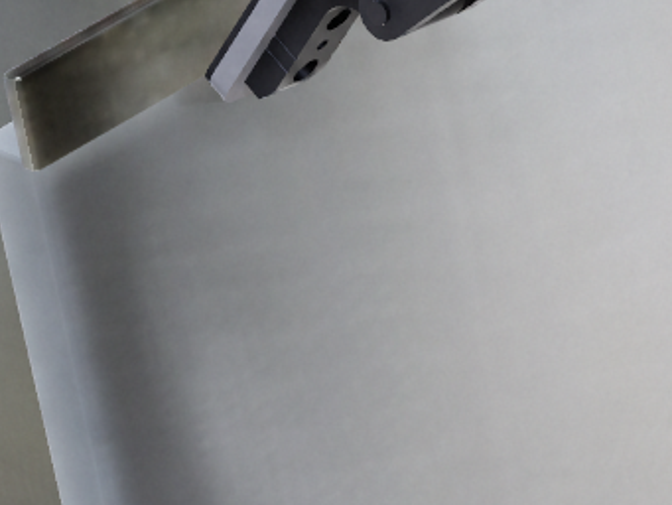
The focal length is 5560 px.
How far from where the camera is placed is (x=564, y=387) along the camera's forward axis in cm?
126.3

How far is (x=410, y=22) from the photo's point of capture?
3.566ft

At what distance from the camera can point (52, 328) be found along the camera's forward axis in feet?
3.801

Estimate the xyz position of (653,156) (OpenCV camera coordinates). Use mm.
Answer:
(72, -22, 1263)

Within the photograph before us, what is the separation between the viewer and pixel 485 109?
4.006 feet

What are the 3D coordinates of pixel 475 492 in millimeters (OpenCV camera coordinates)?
(31, 54, 1252)

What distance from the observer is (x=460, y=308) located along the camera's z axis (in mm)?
1232

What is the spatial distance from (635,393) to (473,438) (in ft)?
0.169

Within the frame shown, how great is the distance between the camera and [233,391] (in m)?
1.190

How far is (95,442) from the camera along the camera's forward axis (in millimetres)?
1168

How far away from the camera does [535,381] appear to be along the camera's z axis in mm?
1255

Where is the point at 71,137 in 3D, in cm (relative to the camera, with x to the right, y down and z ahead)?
(-5.4, -2.4, 113.8)

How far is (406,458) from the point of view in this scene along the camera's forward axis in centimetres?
123.3

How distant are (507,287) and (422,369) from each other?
2.9 cm

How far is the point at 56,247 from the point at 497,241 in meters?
0.129

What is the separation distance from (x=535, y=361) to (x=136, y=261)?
129 mm
